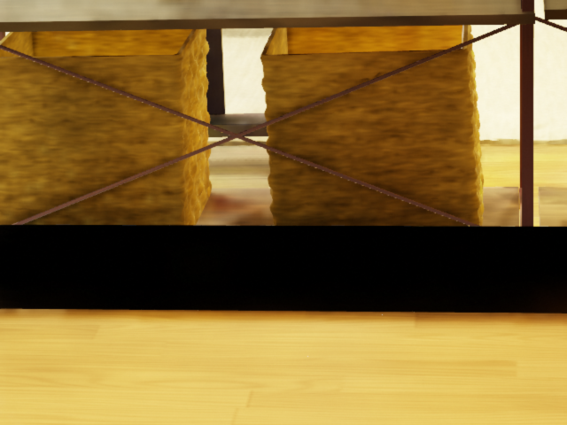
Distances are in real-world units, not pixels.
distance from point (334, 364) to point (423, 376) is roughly 0.4 ft
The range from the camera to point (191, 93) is 9.8 ft.
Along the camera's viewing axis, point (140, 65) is 9.4 ft out.
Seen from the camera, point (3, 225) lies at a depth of 9.6 ft.
